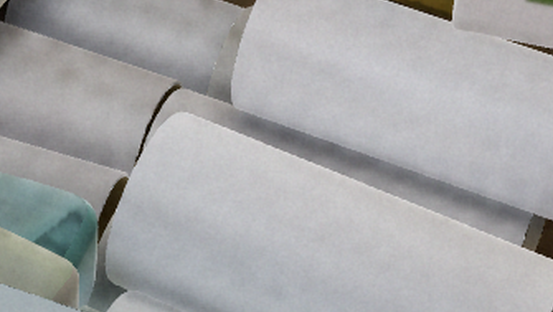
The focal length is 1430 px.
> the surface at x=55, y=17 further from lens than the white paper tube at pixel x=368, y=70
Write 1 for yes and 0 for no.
1
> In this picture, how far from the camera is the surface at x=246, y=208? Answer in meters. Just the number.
0.334
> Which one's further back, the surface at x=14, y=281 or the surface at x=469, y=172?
surface at x=469, y=172
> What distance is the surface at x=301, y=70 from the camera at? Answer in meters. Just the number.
0.395
